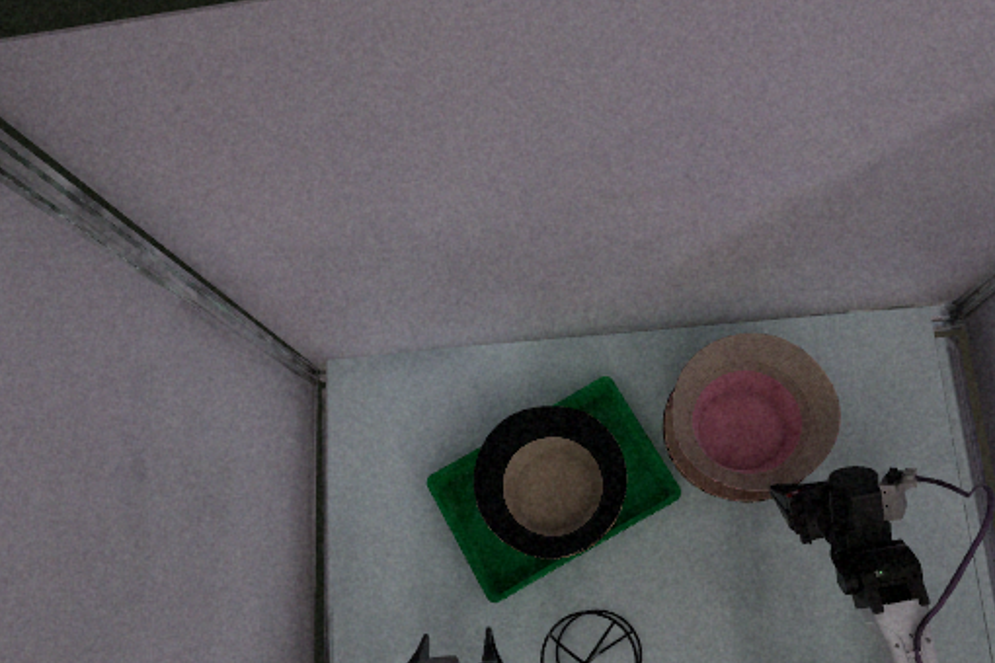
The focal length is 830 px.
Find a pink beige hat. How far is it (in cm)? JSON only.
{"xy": [769, 398], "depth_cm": 135.9}
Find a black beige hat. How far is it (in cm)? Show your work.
Pixel: (555, 457)
Opposite edges: (474, 481), (625, 481)
Size in pixels = 625 − 474 = 151 px
Actual size ≈ 24.4 cm
Depth = focal length × actual size ÷ size in pixels = 830 × 24.4 ÷ 151 = 134.1 cm
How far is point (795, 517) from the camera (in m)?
1.128
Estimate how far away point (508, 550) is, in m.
1.463
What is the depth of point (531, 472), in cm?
144.8
